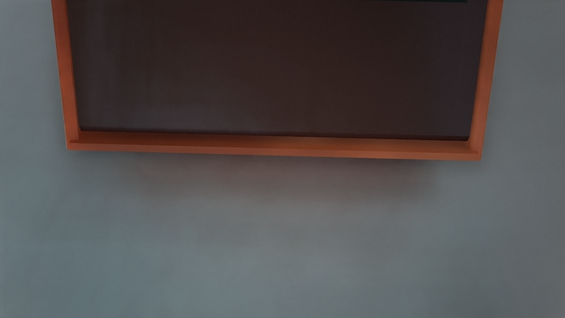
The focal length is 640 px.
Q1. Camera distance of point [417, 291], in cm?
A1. 11.2 centimetres

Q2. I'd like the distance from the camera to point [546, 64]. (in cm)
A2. 14.3 centimetres

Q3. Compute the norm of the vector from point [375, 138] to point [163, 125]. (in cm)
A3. 3.5 centimetres

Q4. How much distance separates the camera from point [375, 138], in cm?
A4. 10.9 centimetres

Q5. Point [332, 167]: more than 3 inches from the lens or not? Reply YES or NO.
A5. YES

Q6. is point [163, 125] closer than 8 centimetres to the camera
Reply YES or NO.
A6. NO

